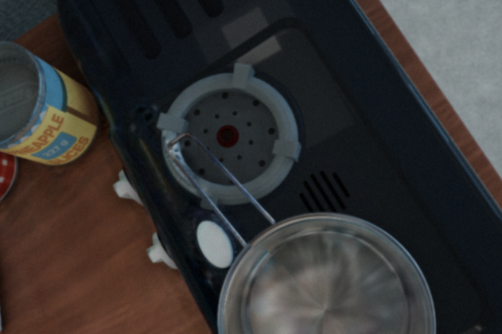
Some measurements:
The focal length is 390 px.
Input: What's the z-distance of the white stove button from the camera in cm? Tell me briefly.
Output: Around 22.2 cm.
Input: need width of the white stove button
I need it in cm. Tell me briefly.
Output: I'd estimate 1.7 cm.
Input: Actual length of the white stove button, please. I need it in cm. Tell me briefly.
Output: My estimate is 3.0 cm.
